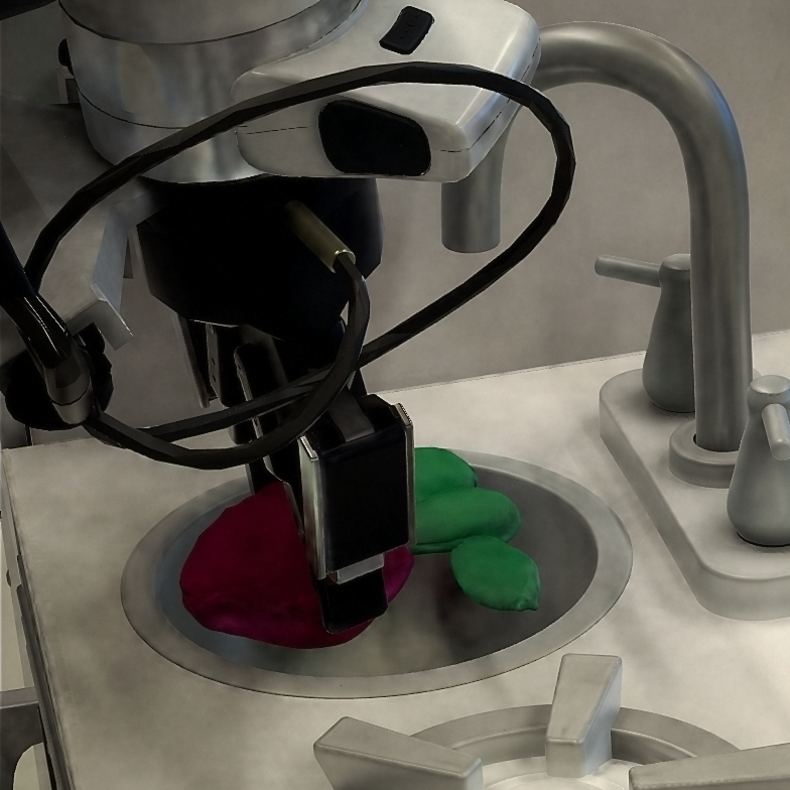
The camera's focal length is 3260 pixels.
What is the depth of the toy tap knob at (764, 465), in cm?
104.6
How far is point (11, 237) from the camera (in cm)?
90.3
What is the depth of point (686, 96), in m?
1.008
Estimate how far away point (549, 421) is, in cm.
114.1
